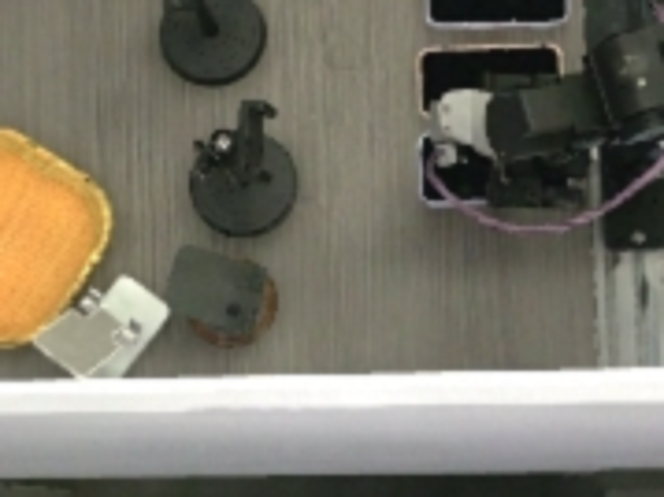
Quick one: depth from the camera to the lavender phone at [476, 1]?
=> approximately 5.1 ft
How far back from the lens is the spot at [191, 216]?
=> approximately 5.1 ft
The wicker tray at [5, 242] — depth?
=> approximately 5.1 ft
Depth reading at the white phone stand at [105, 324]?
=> approximately 4.8 ft
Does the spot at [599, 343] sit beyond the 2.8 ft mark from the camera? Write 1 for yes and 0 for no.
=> 1
